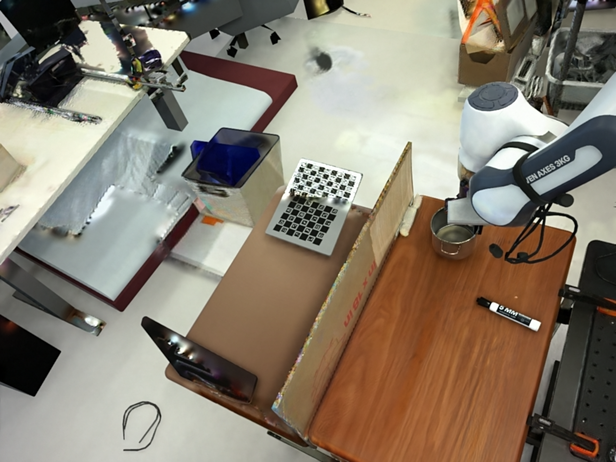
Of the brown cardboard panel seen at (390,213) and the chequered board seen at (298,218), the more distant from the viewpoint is the chequered board.
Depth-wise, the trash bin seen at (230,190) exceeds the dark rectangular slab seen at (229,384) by 920 mm.
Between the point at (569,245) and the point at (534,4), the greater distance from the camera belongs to the point at (534,4).
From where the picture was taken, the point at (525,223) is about 689 mm away.
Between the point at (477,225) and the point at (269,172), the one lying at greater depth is the point at (269,172).
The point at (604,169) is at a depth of 547 mm.
